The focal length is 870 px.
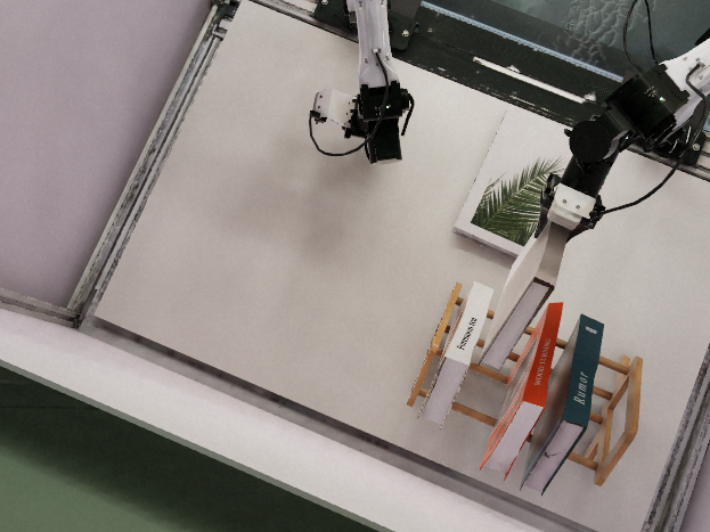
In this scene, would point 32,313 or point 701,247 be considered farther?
point 701,247

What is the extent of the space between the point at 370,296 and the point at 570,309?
381 mm

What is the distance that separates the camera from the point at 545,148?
1.67 m

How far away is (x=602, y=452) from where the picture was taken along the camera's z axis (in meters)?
1.49

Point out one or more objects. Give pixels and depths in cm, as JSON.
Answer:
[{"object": "wooden shelf", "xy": [625, 371], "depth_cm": 154.1}, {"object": "teal book", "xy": [563, 402], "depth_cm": 134.1}, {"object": "white book", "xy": [466, 324], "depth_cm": 144.2}, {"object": "orange book", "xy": [537, 353], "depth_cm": 139.4}]

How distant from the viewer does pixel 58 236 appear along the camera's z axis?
62.32 inches

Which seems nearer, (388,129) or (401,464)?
(388,129)

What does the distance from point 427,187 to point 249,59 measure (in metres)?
0.45

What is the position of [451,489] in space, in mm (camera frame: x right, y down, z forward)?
(181, 418, 1629)

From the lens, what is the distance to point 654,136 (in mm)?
1178

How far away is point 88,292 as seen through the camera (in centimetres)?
173.8

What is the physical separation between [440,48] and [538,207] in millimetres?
385

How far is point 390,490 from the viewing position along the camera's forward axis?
1.01 metres

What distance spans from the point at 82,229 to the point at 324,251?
18.11 inches

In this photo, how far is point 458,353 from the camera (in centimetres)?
137.7

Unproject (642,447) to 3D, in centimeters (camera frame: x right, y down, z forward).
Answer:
(53.3, 33.6, 161.0)

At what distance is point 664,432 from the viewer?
1613 millimetres

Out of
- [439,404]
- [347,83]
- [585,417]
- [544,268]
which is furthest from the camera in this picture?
[347,83]
